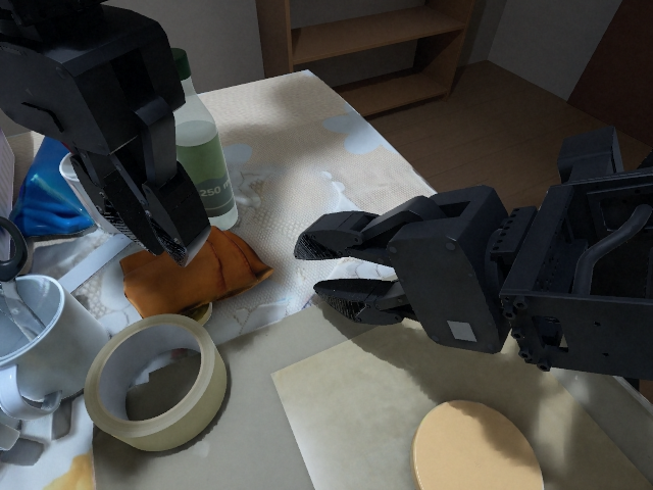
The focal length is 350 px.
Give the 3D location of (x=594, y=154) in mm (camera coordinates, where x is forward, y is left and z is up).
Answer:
(210, -159, 54)

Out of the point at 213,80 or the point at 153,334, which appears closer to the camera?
the point at 153,334

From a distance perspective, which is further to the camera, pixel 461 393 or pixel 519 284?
pixel 461 393

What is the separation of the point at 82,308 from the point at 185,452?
149 mm

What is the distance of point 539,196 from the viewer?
162.7cm

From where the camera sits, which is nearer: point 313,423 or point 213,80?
point 313,423

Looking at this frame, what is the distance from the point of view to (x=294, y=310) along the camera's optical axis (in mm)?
368

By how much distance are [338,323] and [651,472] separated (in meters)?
0.273

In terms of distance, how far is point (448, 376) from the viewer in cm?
32.0

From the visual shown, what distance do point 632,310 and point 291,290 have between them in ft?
0.989

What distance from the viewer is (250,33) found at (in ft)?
5.616

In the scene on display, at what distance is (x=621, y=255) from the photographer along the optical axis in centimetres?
48.5

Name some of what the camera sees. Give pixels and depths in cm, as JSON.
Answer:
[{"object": "long flat strip", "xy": [90, 264], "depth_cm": 40.0}, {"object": "scissors", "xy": [30, 325], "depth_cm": 29.2}]

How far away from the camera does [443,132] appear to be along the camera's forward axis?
1968mm

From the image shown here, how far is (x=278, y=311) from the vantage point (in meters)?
0.367

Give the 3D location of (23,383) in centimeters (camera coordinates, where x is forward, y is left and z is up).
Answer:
(27.1, 23.2, -10.6)

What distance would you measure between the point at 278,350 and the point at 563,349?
9.64 inches

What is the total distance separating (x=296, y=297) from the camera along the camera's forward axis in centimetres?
37.8
